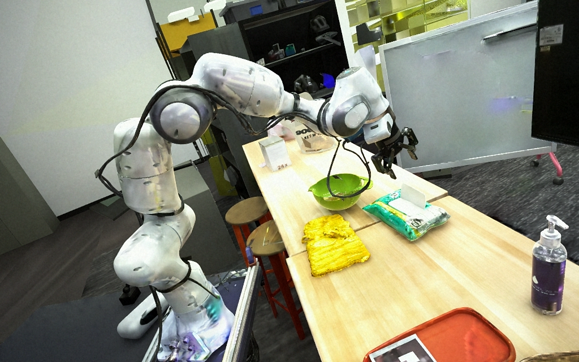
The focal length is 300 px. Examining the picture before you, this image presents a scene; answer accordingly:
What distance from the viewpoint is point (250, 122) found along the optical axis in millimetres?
2500

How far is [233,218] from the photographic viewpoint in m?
2.014

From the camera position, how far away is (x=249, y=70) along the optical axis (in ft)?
1.943

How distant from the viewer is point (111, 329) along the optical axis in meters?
1.042

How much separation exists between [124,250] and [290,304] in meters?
1.257

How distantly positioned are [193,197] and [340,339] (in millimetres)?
1944

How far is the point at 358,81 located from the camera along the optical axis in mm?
714

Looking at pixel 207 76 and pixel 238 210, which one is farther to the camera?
pixel 238 210

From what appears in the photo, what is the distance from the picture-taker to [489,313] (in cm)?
60.8

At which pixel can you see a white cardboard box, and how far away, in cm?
(280, 153), 164.8 cm

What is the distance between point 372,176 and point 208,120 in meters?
0.904

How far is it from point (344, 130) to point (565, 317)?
56.6cm

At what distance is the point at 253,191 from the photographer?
2.677m

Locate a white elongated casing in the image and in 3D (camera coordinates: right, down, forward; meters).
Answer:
(126, 330), at (-0.516, 0.473, 0.938)

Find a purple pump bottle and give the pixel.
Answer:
(545, 297)

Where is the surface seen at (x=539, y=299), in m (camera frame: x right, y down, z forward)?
(0.479, 0.227, 0.567)

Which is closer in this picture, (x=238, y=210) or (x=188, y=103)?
(x=188, y=103)

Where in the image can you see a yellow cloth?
[342,241]

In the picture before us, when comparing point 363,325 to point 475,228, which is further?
point 475,228

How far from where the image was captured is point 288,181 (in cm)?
149.9

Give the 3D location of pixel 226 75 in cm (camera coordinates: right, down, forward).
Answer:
(-12.2, -20.5, 57.4)
